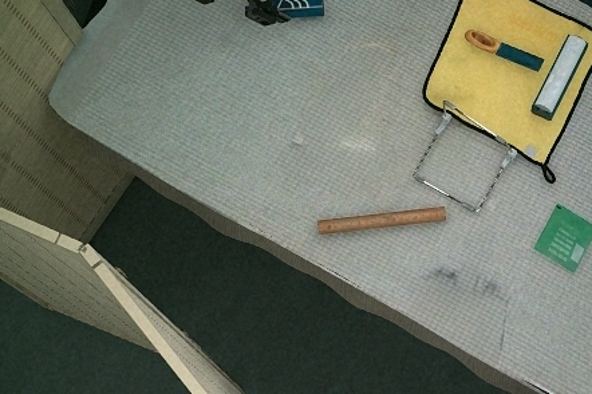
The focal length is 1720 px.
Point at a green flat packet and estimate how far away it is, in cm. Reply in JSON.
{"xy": [572, 233], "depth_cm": 317.5}
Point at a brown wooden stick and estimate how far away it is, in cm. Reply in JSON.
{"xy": [359, 220], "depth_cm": 314.7}
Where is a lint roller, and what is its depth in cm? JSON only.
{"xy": [545, 95], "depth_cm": 318.4}
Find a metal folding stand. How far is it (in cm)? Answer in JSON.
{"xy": [509, 156], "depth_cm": 319.7}
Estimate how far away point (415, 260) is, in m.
3.159
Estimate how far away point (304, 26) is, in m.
3.260
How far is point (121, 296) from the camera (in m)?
2.151
